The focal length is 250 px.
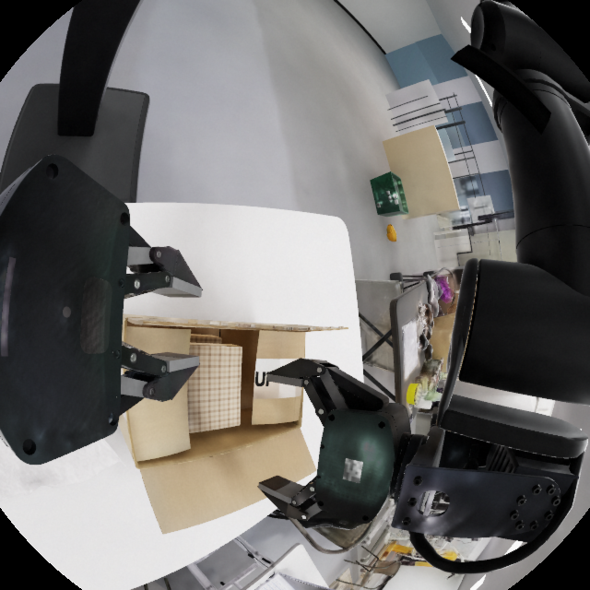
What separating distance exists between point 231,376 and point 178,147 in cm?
127.5

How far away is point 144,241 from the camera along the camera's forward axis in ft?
0.345

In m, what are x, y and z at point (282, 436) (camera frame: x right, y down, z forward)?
(-0.016, 0.180, 0.285)

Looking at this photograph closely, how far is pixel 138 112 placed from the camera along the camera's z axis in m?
0.675

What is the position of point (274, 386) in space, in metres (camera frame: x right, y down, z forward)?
(-0.026, 0.114, 0.298)

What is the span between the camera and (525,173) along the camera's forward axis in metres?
0.096

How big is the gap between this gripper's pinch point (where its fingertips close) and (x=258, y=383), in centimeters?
16.3

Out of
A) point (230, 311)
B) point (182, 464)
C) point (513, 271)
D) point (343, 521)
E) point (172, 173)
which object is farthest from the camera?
point (172, 173)

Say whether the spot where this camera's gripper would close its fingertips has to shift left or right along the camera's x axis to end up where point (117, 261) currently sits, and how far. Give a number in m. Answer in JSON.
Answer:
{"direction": "right", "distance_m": 0.017}

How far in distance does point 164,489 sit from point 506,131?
0.415 metres

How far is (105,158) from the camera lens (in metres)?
0.614

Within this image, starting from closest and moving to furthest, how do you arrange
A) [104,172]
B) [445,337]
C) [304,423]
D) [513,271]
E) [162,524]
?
[513,271]
[162,524]
[304,423]
[104,172]
[445,337]

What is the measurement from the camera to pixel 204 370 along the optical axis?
25.8 cm

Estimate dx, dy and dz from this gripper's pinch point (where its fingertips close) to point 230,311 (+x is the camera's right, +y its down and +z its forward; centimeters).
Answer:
(-1.8, 0.3, 20.2)

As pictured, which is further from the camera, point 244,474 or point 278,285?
point 278,285

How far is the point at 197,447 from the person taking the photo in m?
0.219

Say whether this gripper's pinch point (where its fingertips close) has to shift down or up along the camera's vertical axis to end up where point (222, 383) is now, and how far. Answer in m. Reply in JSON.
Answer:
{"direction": "down", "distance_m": 0.083}

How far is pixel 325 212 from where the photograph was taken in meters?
1.953

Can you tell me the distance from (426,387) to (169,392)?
1369mm

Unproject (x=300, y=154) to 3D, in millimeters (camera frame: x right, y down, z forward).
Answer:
(40, -1111, 1769)

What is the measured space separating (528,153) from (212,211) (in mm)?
369

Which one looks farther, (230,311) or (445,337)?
(445,337)

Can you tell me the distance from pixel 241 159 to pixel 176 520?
1.604 m

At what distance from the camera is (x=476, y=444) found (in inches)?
5.21

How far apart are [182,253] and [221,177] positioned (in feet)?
3.779

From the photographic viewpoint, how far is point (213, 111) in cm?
119.8

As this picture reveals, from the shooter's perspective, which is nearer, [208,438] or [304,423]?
[208,438]
